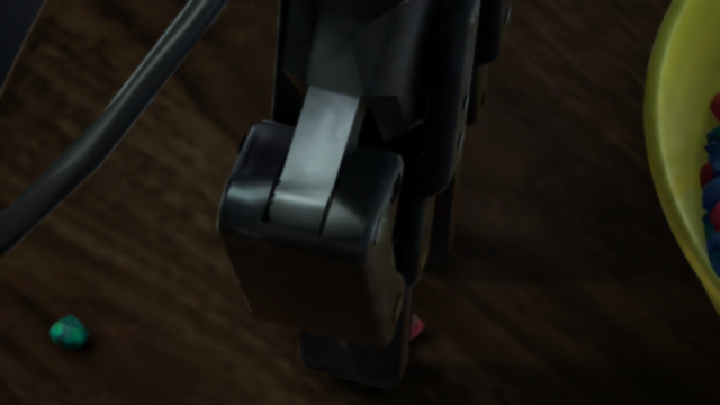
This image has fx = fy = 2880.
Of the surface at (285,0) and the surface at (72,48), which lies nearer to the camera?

The surface at (285,0)

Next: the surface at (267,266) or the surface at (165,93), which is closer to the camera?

The surface at (267,266)

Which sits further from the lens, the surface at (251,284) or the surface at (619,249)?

The surface at (619,249)

